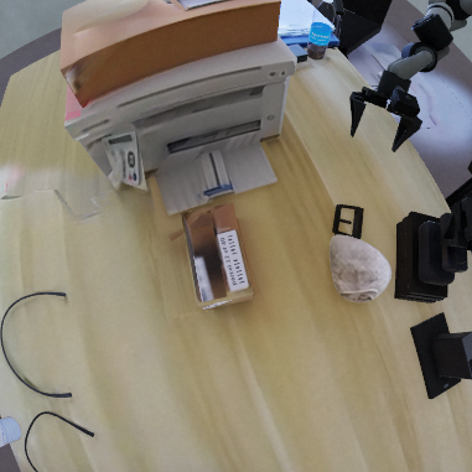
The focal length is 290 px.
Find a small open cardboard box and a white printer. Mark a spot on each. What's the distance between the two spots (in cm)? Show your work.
Small open cardboard box: at (203, 245), depth ≈ 55.3 cm
White printer: at (221, 96), depth ≈ 45.7 cm
Gap in the image plane ≈ 26.3 cm
Depth gap = 55.3 - 45.7 = 9.6 cm
Straight-line distance = sqrt(gap in the image plane^2 + depth gap^2) = sqrt(26.3^2 + 9.6^2) = 28.0 cm
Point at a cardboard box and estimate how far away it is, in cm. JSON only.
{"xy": [107, 60], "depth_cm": 31.6}
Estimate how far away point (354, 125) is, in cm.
49.0
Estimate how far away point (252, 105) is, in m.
0.509
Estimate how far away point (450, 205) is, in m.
1.003
